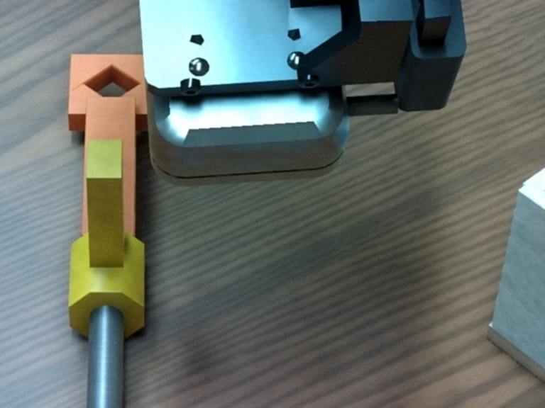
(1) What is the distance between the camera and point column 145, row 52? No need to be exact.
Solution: 37 cm.
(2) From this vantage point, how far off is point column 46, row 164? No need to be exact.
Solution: 59 cm.
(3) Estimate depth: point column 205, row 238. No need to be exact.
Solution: 57 cm.
